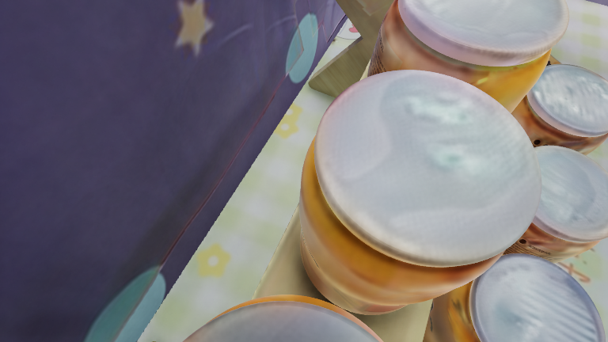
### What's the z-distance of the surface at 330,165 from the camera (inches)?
~3.1 in

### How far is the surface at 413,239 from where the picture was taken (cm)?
~7.0 cm

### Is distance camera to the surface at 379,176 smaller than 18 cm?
yes

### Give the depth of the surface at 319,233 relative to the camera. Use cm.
~8.8 cm

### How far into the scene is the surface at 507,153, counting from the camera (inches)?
~3.2 in

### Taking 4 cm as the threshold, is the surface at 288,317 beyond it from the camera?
yes

